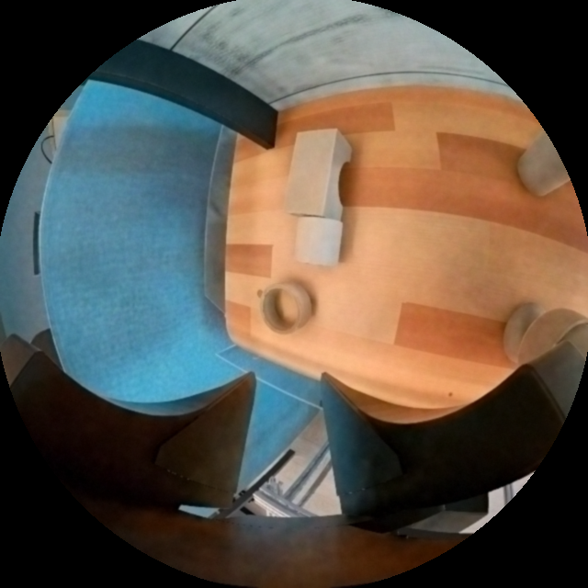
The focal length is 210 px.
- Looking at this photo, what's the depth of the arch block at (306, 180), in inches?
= 4.4
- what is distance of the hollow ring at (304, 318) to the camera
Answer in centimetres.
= 15.1
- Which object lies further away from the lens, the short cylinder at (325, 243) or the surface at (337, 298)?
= surface at (337, 298)
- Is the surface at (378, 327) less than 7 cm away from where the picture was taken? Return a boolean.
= False
